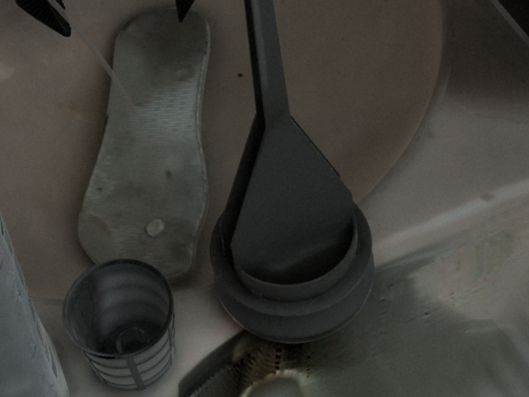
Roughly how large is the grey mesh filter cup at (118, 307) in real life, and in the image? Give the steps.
True span ≈ 7.8 cm
Edges: (118, 258), (118, 389)
Span in the image = 389 - 258 = 131 px
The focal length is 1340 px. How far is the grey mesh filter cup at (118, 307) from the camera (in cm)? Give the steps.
Distance = focal length × true span / span in the image = 1340 × 7.8 / 131 = 79.8 cm
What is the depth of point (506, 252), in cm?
85.7
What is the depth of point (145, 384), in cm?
79.7
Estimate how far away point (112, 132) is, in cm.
108.8
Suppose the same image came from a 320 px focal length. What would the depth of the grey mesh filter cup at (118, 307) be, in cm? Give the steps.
Distance = focal length × true span / span in the image = 320 × 7.8 / 131 = 19.1 cm
